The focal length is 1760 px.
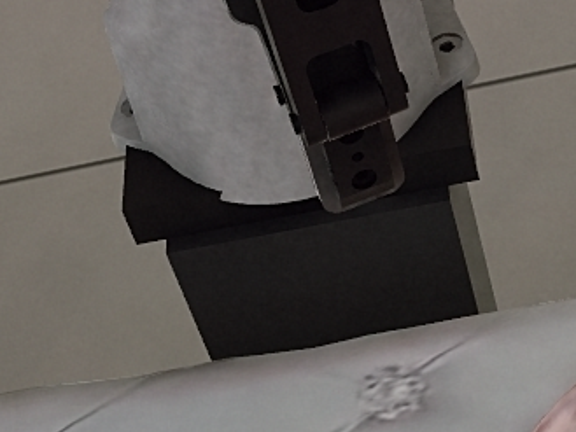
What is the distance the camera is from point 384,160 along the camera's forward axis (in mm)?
424

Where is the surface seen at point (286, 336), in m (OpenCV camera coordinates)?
(-0.001, 0.062, 0.900)

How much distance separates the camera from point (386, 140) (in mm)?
430

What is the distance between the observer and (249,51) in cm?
78.5

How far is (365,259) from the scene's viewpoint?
86.1cm

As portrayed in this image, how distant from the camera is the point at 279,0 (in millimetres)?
366

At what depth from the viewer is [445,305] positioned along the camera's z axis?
0.886 meters

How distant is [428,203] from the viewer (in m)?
0.836

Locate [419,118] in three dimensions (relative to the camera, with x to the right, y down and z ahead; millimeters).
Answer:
(63, -47, 843)

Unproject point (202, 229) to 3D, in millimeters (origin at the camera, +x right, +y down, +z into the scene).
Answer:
(-42, 7, 858)

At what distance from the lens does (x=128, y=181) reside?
0.862m

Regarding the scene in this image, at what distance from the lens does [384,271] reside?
2.847ft
